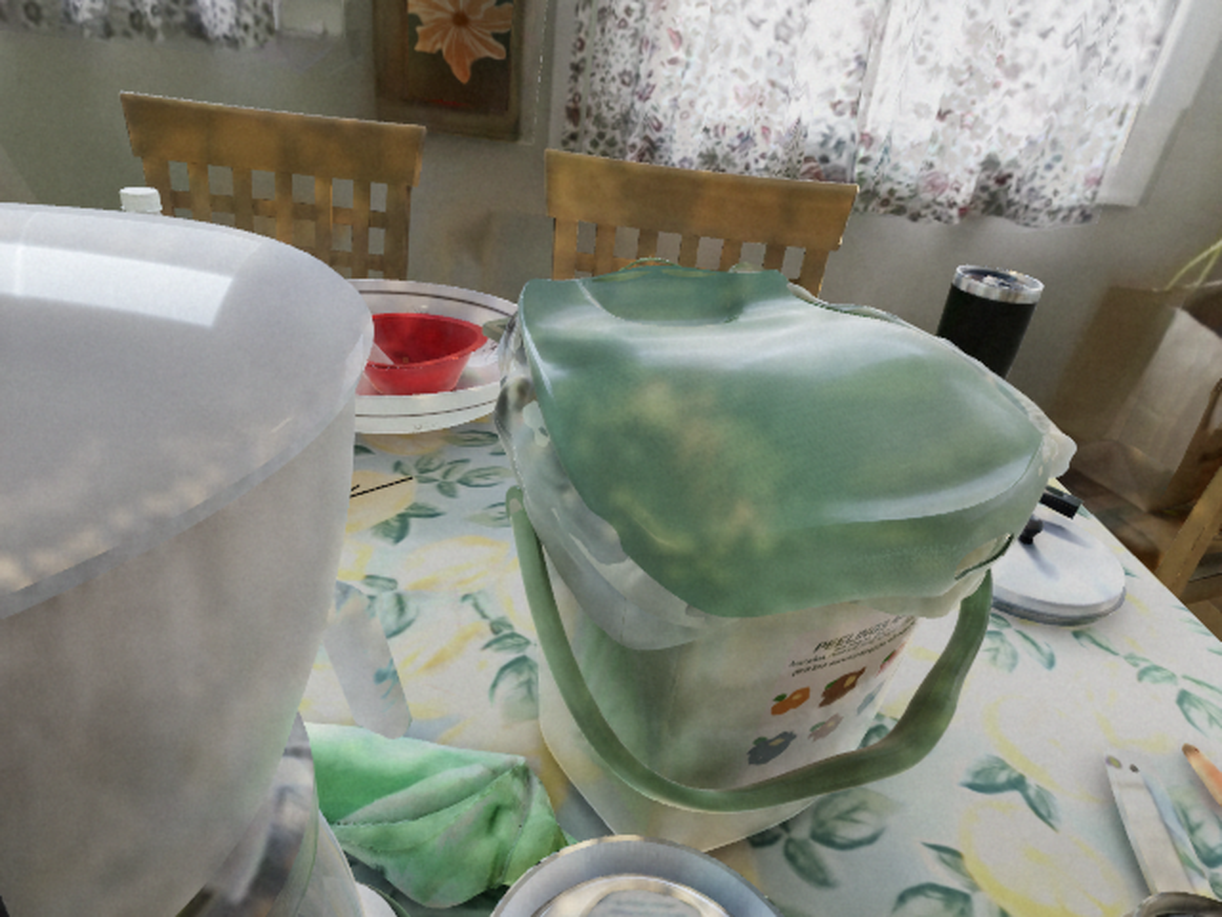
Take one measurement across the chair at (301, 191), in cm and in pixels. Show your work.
True size ≈ 38.1 cm
Endpoints: (145, 174), (410, 204)
Size in pixels = √((410 − 145)² + (204 − 174)²) = 267 px
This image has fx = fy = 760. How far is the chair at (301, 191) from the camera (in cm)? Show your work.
Distance = focal length × true size ÷ size in pixels = 760 × 38.1 ÷ 267 = 108.4 cm
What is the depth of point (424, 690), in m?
0.459
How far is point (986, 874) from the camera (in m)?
0.393
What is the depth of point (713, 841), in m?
0.378
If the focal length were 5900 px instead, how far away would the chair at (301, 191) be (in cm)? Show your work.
Distance = focal length × true size ÷ size in pixels = 5900 × 38.1 ÷ 267 = 841.9 cm
